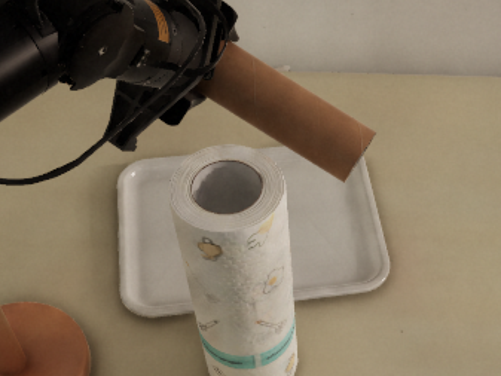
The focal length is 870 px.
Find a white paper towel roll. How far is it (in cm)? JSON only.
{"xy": [254, 271], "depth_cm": 62.7}
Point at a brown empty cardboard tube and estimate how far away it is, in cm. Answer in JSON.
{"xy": [241, 92], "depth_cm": 69.8}
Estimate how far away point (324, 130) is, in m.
0.699
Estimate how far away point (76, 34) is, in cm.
47.6
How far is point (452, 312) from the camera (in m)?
0.847
